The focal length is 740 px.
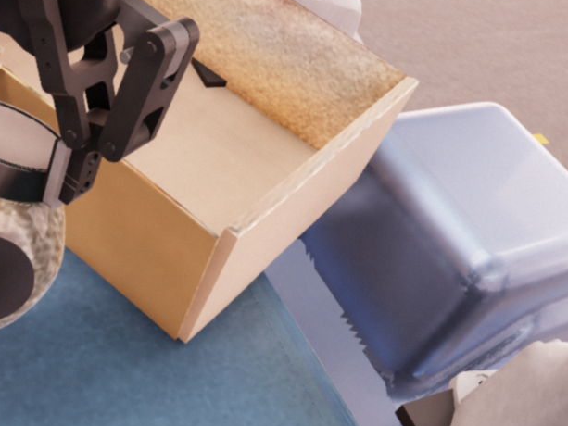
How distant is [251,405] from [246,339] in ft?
0.160

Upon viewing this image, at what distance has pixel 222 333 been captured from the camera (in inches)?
19.28

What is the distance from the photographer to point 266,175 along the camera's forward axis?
0.611 metres

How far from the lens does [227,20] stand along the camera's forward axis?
25.30 inches

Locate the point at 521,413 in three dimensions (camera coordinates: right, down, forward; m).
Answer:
(0.134, 0.114, 0.433)

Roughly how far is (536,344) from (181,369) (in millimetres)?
218

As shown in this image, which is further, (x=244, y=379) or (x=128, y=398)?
(x=244, y=379)

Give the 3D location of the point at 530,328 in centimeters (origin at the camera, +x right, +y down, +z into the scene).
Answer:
(22.1, 10.4, 68.8)

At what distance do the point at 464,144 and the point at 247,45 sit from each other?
0.219 metres

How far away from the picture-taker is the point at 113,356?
44.8 centimetres

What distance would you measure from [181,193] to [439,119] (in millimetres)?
278

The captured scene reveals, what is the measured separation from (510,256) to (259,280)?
0.210 m

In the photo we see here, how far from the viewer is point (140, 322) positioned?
1.548 ft

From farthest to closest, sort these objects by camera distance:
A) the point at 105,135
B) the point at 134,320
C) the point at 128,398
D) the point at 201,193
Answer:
the point at 201,193
the point at 134,320
the point at 128,398
the point at 105,135

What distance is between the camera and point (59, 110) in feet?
0.940

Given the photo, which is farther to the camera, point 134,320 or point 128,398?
point 134,320

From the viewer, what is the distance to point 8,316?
1.084 ft

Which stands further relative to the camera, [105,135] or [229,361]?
[229,361]

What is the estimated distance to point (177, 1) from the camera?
660mm

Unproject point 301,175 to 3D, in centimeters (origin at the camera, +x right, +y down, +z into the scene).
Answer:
(1.0, -2.3, 45.2)

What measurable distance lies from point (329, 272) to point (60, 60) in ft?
1.627

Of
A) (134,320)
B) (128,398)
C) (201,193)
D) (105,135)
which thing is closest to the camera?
(105,135)

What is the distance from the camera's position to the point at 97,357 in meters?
0.444
